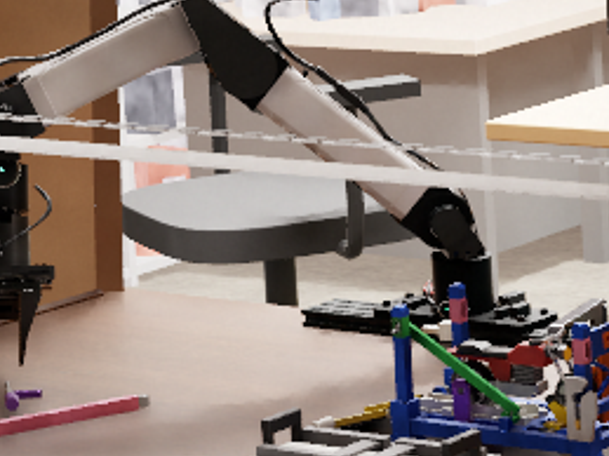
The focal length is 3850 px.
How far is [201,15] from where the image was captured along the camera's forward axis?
387.8 centimetres

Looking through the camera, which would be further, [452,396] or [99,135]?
[99,135]

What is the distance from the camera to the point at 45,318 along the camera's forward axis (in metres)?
4.250

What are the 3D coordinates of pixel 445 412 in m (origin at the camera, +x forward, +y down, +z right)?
(3.596, 0.173, 0.132)

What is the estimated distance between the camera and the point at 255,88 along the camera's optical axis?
3.899 meters

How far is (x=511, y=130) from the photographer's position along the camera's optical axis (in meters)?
5.232

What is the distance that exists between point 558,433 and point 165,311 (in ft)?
2.708

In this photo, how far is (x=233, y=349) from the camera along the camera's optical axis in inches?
159.20

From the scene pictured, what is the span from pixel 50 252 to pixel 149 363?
1.112 ft

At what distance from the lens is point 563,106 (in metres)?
5.330

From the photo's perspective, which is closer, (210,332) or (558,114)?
(210,332)

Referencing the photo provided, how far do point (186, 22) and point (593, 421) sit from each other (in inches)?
27.49

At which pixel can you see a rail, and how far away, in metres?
(29, 424), 3.749 metres

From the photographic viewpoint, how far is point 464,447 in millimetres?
3390

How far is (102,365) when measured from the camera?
400.9 cm

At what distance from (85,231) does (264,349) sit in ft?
1.270

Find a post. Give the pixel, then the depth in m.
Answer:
(400, 353), 3.570 m

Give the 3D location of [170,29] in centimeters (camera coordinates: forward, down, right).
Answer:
(389.3, -20.1, -13.6)

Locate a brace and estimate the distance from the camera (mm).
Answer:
[447,360], 3554 mm

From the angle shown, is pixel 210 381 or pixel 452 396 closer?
pixel 452 396
